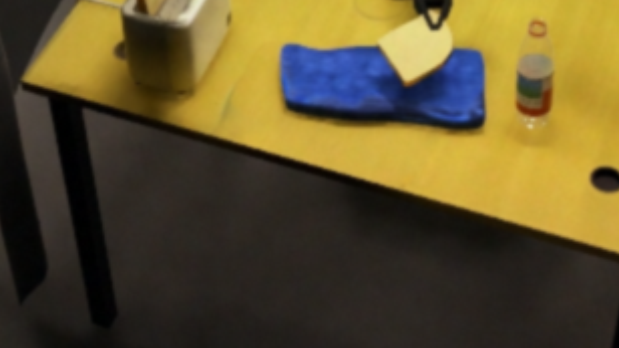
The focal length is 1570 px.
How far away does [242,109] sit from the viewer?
107.29 inches

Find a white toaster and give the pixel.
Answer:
[203,25]

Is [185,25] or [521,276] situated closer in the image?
[185,25]

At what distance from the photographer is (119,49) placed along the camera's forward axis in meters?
2.854

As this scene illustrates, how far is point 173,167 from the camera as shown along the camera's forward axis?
3.620m

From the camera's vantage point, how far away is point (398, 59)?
265.9 centimetres

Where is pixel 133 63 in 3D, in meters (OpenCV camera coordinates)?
(-0.302, -0.191, 2.723)

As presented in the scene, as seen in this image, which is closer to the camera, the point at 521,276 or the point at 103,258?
the point at 103,258

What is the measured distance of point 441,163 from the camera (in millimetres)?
2631

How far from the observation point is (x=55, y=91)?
276.7cm

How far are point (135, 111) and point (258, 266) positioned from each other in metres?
0.783

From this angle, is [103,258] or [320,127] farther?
[103,258]

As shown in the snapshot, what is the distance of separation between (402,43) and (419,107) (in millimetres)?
114

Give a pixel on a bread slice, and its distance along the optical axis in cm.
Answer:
(421,59), 265.7 cm

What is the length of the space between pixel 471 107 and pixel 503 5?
1.008ft

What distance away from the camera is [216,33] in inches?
109.31

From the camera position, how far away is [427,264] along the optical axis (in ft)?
11.201

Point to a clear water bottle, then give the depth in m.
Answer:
(529, 63), 2.569 m

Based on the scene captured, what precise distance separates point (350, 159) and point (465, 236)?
88.4 centimetres

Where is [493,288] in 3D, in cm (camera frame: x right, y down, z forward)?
(39.5, 24.7, 336.6)
